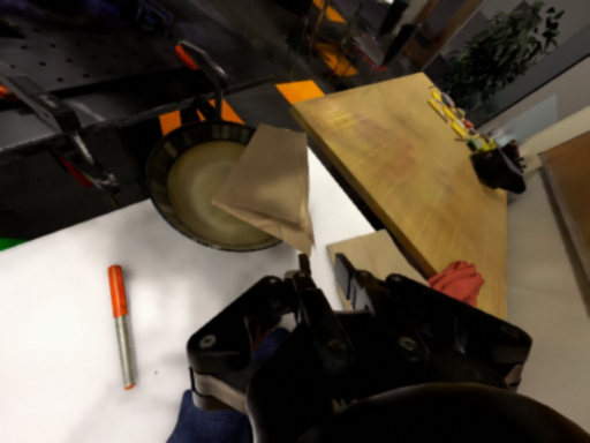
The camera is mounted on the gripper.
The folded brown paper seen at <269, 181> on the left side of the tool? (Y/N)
Y

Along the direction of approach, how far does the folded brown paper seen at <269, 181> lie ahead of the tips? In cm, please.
about 9.2 centimetres

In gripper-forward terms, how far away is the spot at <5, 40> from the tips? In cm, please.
about 10.6 centimetres

